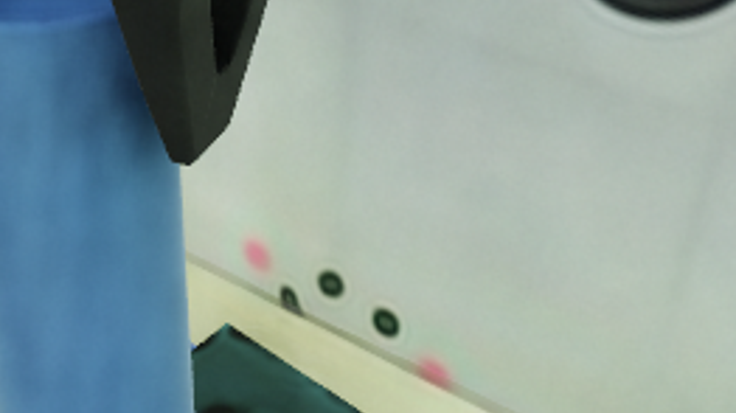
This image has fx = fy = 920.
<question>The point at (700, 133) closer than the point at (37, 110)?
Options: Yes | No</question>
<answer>No</answer>
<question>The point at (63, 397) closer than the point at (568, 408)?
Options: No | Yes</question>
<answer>Yes</answer>
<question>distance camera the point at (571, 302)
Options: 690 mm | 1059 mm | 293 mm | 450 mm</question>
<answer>293 mm</answer>
